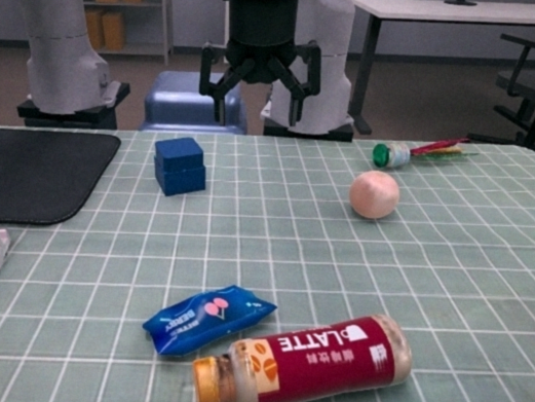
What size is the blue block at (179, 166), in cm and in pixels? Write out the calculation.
Actual size ≈ 8.4 cm
Edges: (176, 138), (183, 193)
Size in pixels = √((183 − 176)² + (193 − 138)²) = 55 px
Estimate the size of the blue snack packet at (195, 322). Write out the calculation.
Actual size ≈ 10.9 cm
Edges: (153, 341), (255, 297)
Size in pixels = √((255 − 153)² + (341 − 297)²) = 111 px
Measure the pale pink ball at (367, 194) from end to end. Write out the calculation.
Actual size ≈ 6.3 cm
Edges: (349, 194), (399, 194)
Size in pixels = 399 − 349 = 50 px
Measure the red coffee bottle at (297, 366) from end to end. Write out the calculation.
Actual size ≈ 15.5 cm
Edges: (217, 382), (409, 346)
Size in pixels = √((409 − 217)² + (382 − 346)²) = 195 px
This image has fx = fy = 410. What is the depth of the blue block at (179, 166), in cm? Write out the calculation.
Distance = focal length × actual size ÷ size in pixels = 410 × 8.4 ÷ 55 = 62.6 cm
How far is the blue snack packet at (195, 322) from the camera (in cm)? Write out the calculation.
Distance = focal length × actual size ÷ size in pixels = 410 × 10.9 ÷ 111 = 40.3 cm
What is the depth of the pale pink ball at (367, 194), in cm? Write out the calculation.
Distance = focal length × actual size ÷ size in pixels = 410 × 6.3 ÷ 50 = 51.7 cm
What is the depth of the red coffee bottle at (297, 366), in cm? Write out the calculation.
Distance = focal length × actual size ÷ size in pixels = 410 × 15.5 ÷ 195 = 32.6 cm
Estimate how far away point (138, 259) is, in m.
0.480
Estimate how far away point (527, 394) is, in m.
0.352
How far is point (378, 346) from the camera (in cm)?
32.3
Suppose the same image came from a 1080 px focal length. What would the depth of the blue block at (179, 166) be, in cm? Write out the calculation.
Distance = focal length × actual size ÷ size in pixels = 1080 × 8.4 ÷ 55 = 164.9 cm
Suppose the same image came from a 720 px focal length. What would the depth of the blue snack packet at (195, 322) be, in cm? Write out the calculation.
Distance = focal length × actual size ÷ size in pixels = 720 × 10.9 ÷ 111 = 70.7 cm
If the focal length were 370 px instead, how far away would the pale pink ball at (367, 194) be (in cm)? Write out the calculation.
Distance = focal length × actual size ÷ size in pixels = 370 × 6.3 ÷ 50 = 46.6 cm
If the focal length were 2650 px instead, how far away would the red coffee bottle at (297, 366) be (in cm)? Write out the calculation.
Distance = focal length × actual size ÷ size in pixels = 2650 × 15.5 ÷ 195 = 210.6 cm
